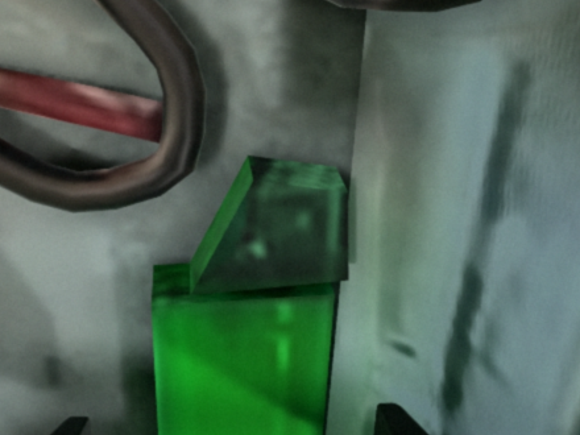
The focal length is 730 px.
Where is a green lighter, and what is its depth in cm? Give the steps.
Position in the image: (233, 307)
Edge pixels: (153, 330), (330, 330)
Apparent span = 330 - 153 = 177 px
True span ~ 2.4 cm
Distance from the camera = focal length * true span / apparent span = 730 * 2.4 / 177 = 9.9 cm
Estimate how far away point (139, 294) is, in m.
0.110
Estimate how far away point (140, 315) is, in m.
0.112
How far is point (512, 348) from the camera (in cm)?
8.4
